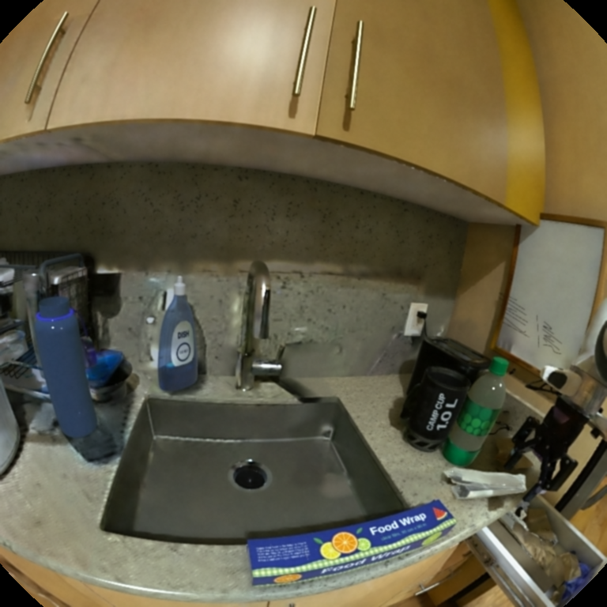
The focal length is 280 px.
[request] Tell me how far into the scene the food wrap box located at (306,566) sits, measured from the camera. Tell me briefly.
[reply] Approximately 22.6 cm.
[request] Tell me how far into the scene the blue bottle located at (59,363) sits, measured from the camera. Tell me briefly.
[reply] Approximately 33.7 cm.
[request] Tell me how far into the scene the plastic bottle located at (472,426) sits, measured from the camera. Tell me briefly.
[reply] Approximately 44.4 cm.
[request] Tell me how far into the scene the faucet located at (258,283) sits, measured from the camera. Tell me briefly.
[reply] Approximately 47.8 cm.
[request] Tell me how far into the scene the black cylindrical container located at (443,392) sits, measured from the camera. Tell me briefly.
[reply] Approximately 48.2 cm.
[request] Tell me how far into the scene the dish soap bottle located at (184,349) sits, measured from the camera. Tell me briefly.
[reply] Approximately 63.7 cm.
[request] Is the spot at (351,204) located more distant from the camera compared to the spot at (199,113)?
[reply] Yes
